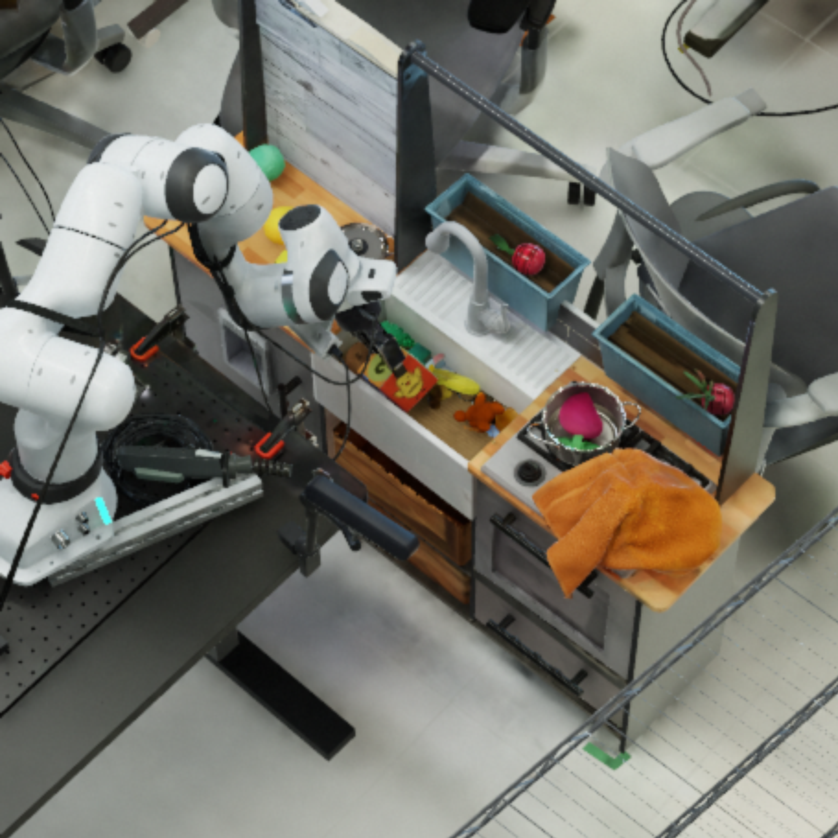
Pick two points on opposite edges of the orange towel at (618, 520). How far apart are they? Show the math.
True span: about 24.4 cm
Edge pixels: (556, 536), (712, 497)
Apparent span = sqrt((712 - 556)^2 + (536 - 497)^2) = 161 px
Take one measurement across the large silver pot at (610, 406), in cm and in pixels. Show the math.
True span: about 13.4 cm
Edge pixels: (558, 458), (607, 388)
Apparent span = sqrt((607 - 558)^2 + (458 - 388)^2) = 85 px
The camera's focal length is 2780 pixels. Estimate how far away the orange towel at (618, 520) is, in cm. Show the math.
Depth = focal length * true span / apparent span = 2780 * 24.4 / 161 = 421.3 cm
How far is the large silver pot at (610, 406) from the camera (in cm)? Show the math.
Depth = focal length * true span / apparent span = 2780 * 13.4 / 85 = 438.3 cm
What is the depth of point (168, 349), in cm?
430.2
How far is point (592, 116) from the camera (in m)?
5.46
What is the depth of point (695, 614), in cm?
456.0
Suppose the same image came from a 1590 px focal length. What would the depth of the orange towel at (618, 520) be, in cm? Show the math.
Depth = focal length * true span / apparent span = 1590 * 24.4 / 161 = 241.0 cm
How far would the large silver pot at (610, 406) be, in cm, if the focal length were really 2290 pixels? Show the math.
Depth = focal length * true span / apparent span = 2290 * 13.4 / 85 = 361.0 cm
